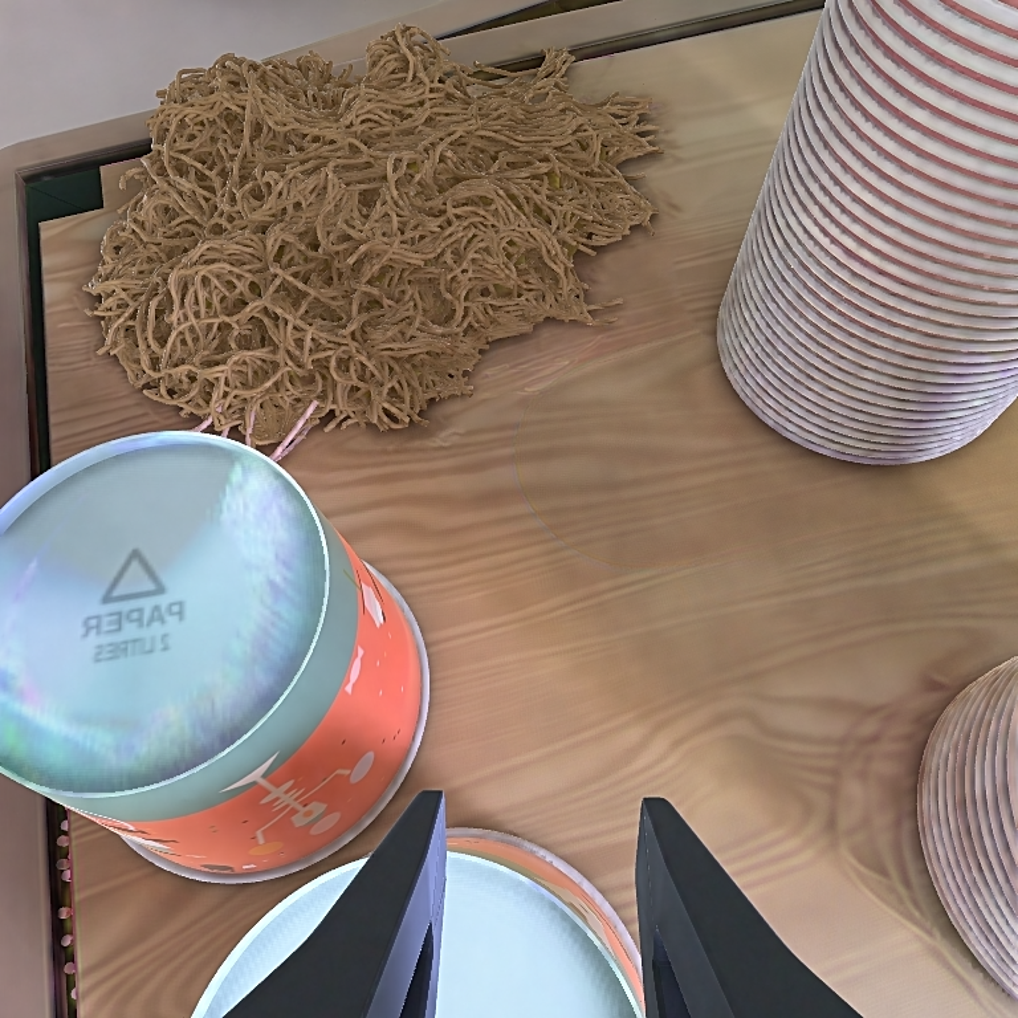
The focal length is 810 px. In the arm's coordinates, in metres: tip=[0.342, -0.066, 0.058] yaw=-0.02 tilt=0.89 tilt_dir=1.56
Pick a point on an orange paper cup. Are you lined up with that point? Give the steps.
Orange paper cup: at (207, 664)
Spot straight below the gripper: (536, 878)
Offset right in the picture ~ -0.108 m
Offset up in the picture ~ 0.061 m
Picture right, in the arm's axes = (cos(yaw), sin(yaw)) = (cos(-0.02), sin(-0.02)) = (1.000, -0.020)
Picture up, in the arm's axes = (-sin(yaw), cos(yaw)) = (0.020, 1.000)
Move = offset right * picture right + offset up * picture up = -0.108 * (1.000, -0.020) + 0.061 * (0.020, 1.000) = (-0.107, 0.063) m
Target = tip + move = (0.342, -0.066) + (-0.107, 0.063) = (0.235, -0.003) m
Distance to move = sqrt((-0.107)**2 + 0.063**2) = 0.124 m
Lined up (within 0.02 m)? 0.124 >= 0.02, so no
